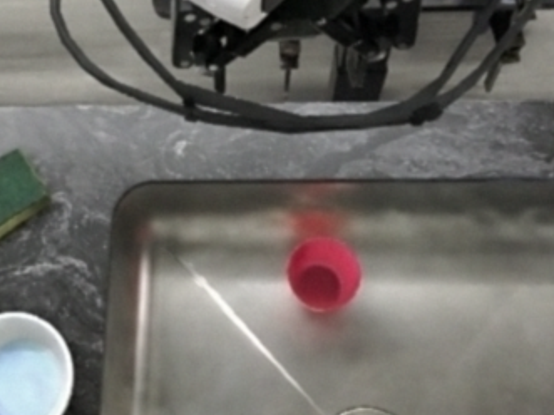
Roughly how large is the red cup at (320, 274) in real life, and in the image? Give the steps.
Actual span ≈ 8.4 cm
Endpoints: (287, 274), (361, 274)
Span in pixels = 361 - 287 = 74 px
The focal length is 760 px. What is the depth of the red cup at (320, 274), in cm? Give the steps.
Depth = focal length * actual span / span in pixels = 760 * 8.4 / 74 = 86.3 cm
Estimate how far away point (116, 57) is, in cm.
186.2
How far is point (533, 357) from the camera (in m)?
0.82
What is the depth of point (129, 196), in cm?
82.5
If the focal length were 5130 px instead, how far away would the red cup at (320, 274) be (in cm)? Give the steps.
Depth = focal length * actual span / span in pixels = 5130 * 8.4 / 74 = 582.3 cm
